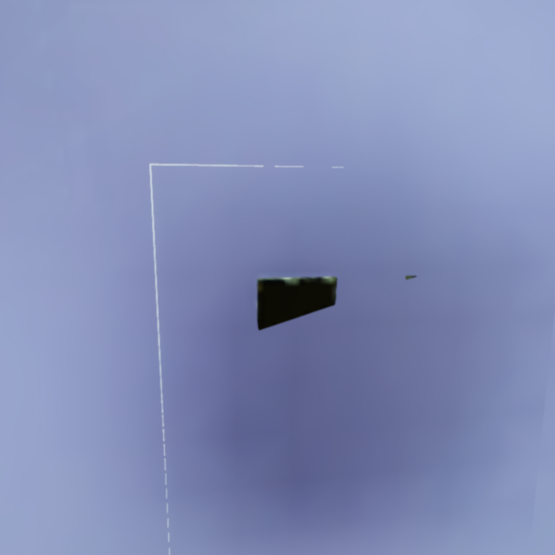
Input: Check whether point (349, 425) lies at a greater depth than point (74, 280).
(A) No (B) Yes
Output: B
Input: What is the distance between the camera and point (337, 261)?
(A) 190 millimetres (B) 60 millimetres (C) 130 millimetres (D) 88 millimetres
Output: C
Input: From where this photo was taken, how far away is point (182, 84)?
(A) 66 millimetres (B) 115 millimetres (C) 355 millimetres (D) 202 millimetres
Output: B
